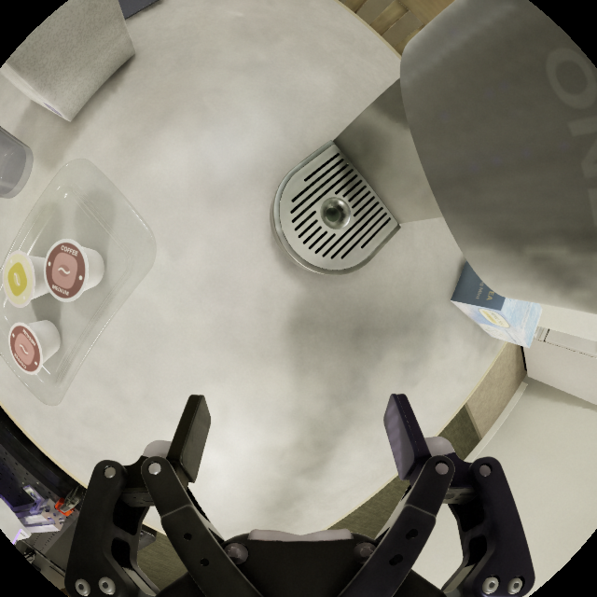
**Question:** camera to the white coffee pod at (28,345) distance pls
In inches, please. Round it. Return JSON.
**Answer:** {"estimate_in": 5}

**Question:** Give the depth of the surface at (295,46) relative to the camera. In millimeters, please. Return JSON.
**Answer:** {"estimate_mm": 205}

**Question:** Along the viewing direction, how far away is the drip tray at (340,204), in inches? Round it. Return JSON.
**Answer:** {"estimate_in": 9}

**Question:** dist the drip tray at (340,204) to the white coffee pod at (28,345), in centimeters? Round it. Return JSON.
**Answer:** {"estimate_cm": 32}

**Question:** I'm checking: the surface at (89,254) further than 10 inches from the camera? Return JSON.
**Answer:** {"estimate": false}

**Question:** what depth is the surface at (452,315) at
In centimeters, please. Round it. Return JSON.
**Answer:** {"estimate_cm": 31}

